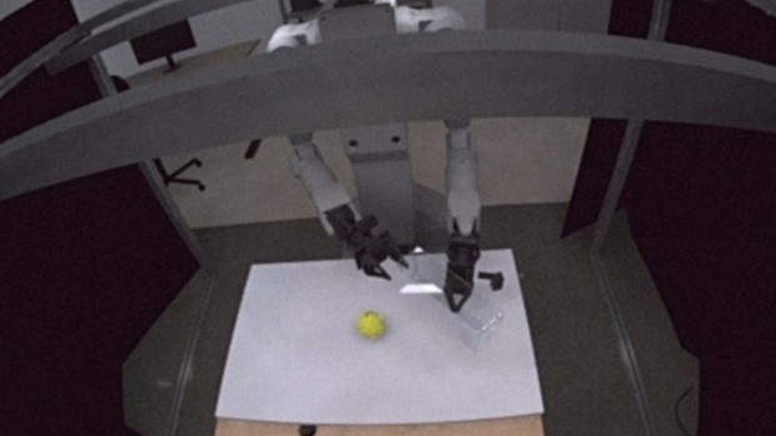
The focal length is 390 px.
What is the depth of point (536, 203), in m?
2.217
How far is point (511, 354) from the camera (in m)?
0.914
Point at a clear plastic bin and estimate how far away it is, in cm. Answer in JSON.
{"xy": [472, 314], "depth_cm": 74.6}
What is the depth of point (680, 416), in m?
1.292
